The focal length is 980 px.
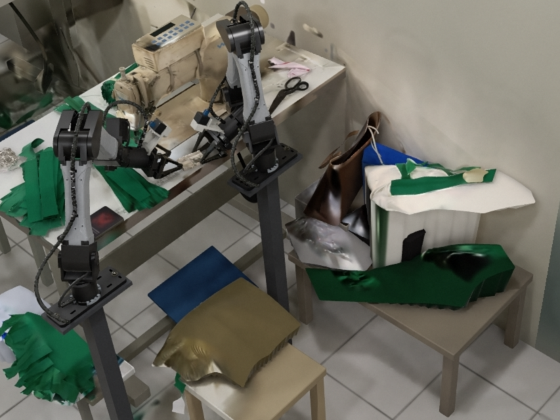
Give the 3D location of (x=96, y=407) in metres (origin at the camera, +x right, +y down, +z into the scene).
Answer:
(-0.568, 0.612, 3.061)

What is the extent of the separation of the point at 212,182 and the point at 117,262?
1.420 feet

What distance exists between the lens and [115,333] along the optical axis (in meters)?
3.28

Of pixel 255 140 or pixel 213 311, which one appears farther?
pixel 213 311

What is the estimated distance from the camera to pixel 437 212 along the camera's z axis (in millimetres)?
2841

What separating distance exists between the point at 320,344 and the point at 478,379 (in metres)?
0.51

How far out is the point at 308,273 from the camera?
2.98m

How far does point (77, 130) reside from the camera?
7.229 ft

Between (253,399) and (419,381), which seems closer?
(253,399)

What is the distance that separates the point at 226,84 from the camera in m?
2.69

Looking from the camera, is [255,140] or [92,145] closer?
[92,145]

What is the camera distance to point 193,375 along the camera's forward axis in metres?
2.66

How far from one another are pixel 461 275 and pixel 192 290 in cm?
94.0

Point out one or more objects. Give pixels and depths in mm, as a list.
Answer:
- green strips (55, 361): 2721 mm
- green fabric strip (35, 208): 2598 mm
- white bag (402, 205): 2769 mm
- olive-brown cushion (255, 331): 2707 mm

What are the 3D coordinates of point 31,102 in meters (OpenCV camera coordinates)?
(-1.084, -0.471, 4.305)

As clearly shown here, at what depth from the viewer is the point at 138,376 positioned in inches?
123.62

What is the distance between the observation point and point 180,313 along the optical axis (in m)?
3.23

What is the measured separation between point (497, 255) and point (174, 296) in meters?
1.08
